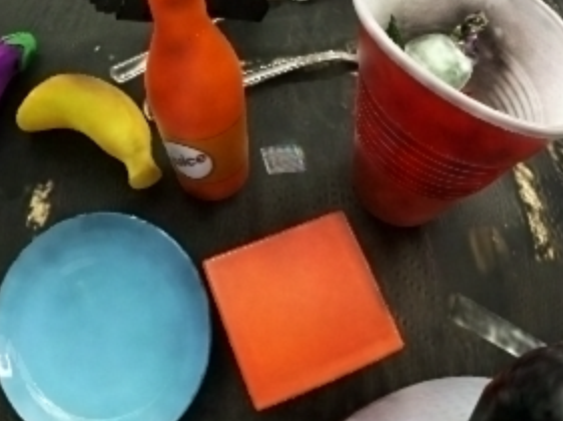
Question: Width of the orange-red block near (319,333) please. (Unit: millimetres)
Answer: 47

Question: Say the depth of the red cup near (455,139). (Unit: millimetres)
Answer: 88

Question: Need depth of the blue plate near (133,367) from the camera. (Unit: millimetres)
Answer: 146

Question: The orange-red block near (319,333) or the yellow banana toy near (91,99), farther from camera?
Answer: yellow banana toy

